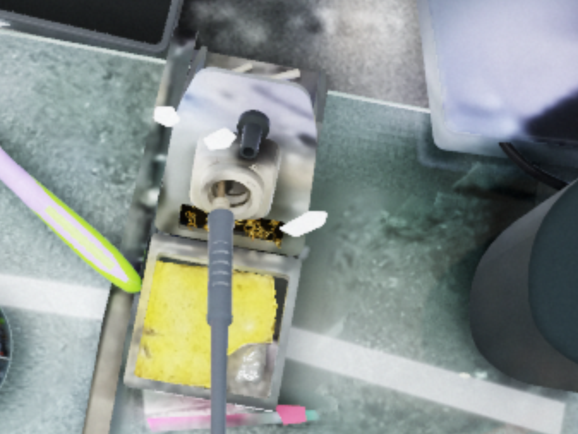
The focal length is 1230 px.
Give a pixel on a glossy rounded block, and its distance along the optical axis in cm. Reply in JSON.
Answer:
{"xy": [566, 72], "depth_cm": 59.3}

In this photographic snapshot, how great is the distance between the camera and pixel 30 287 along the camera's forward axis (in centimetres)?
59.6

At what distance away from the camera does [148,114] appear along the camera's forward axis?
2.015 ft

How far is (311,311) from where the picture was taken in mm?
603

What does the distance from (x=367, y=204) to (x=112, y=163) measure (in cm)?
12.8

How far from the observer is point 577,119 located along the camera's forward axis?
58.7 cm

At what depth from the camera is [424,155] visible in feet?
2.032

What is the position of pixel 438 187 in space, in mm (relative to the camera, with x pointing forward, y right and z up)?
(617, 75, 15)

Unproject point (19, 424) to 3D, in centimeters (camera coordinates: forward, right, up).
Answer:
(58.5, -12.7, -9.8)

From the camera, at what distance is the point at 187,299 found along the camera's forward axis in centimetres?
57.4

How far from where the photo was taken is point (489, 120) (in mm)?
583

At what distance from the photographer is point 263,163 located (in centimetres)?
52.4

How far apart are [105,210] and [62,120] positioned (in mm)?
50
